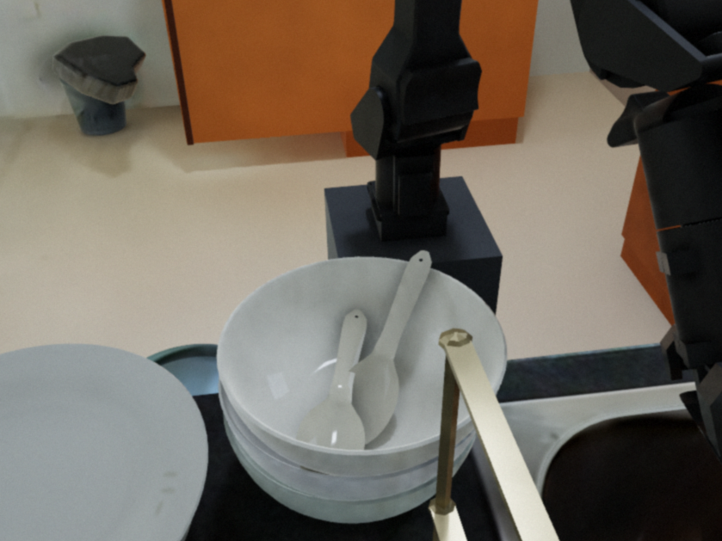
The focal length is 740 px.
range to the gold metal rack located at (535,537) (cm) ... 21.5
lens-to-white spoon located at (380,369) distance (cm) ... 42.5
the gold metal rack located at (535,537) to point (126,354) straight line (cm) ... 30.1
measured distance point (151,363) to the white spoon located at (380,369) (cm) ... 13.6
point (413,62) z-depth (cm) ... 54.5
